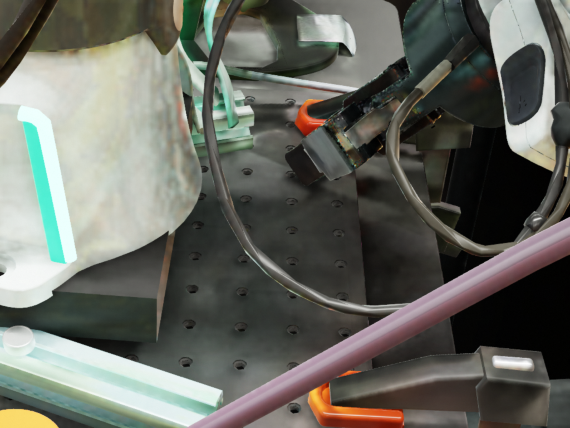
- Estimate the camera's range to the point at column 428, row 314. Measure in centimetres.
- 16.3 cm
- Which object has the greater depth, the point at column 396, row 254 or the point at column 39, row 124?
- The point at column 396, row 254
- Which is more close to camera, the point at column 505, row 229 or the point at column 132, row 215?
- The point at column 132, row 215
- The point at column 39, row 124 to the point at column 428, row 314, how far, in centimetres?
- 32.0 cm
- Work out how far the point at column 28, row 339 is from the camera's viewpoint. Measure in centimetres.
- 49.9 cm
